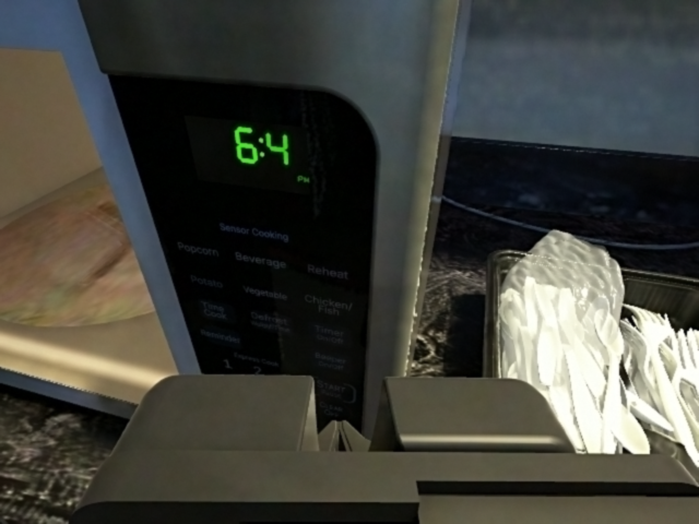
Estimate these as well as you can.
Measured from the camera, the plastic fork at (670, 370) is 35.1 cm away.
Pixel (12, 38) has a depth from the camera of 15.6 cm.
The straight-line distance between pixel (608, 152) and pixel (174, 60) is 66.2 cm.
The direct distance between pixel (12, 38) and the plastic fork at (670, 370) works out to 49.0 cm.
